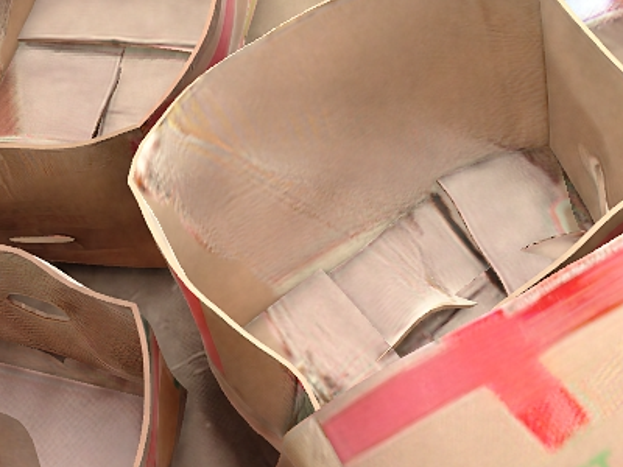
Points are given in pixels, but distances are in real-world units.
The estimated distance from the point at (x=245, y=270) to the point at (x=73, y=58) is 42.2 centimeters.
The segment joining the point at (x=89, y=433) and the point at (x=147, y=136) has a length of 33.9 centimeters.
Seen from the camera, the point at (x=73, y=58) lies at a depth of 141.2 centimeters.
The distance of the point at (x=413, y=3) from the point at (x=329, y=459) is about 44.8 centimeters.
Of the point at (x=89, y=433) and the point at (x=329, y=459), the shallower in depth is the point at (x=329, y=459).
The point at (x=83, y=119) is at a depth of 135.0 centimeters.
